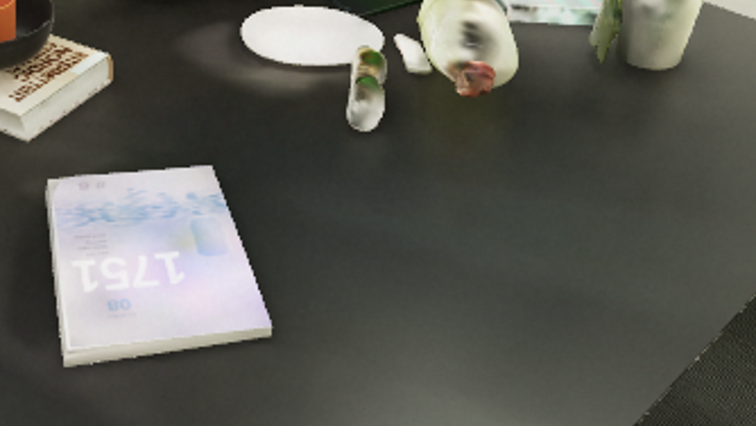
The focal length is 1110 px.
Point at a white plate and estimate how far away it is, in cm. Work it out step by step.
Pixel: (290, 35)
Opposite edges: (242, 36), (381, 36)
Apparent span = 381 - 242 = 139 px
Actual span ≈ 20.9 cm
Depth = focal length · actual span / apparent span = 1110 · 20.9 / 139 = 166.9 cm
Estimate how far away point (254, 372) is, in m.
1.097
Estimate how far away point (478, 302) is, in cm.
118.3
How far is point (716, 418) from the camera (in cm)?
199.8
